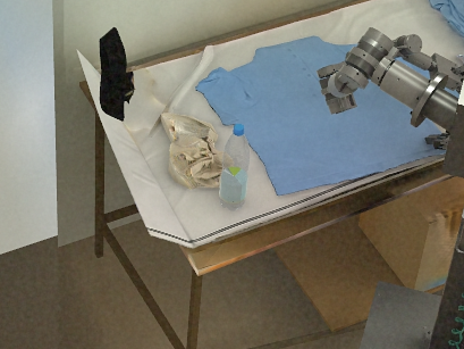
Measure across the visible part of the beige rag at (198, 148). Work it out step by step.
Actual size ≈ 15.0 cm
Opposite edges: (169, 153), (215, 146)
Size in pixels = √((215 − 169)² + (153 − 146)²) = 47 px
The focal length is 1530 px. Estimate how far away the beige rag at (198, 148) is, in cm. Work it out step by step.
Depth = focal length × actual size ÷ size in pixels = 1530 × 15.0 ÷ 47 = 488.3 cm
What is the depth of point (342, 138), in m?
4.86
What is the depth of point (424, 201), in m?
5.13
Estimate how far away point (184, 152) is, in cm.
463.7
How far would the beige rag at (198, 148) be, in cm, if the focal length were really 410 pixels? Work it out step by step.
Depth = focal length × actual size ÷ size in pixels = 410 × 15.0 ÷ 47 = 130.9 cm
